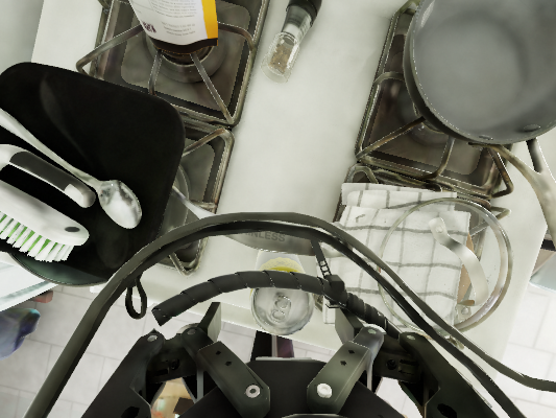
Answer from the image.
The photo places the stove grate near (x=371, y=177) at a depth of 29.7 centimetres.
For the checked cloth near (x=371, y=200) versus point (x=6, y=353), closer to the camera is the checked cloth near (x=371, y=200).
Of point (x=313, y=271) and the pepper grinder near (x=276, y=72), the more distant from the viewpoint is point (x=313, y=271).
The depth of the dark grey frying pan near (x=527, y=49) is 29.3 centimetres.
